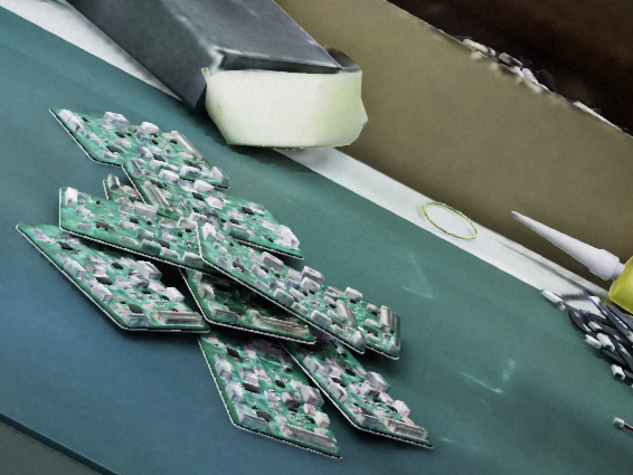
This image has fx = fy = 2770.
How far away from the viewer does the circuit board at pixel (113, 277) sit? Answer: ~1.02 meters
How far away from the viewer does the spot at (199, 294) sit? Answer: ~1.03 meters
How far away from the viewer does the spot at (279, 170) sit? Answer: ~1.22 meters
How far away from the viewer does the spot at (616, 78) sit? Answer: ~1.35 meters
How far away from the viewer does the spot at (445, 193) sit? Answer: ~1.31 meters
How far away from the viewer does the spot at (29, 298) sit? Answer: ~0.97 meters
what depth is the spot at (187, 40) at Answer: ~1.23 meters
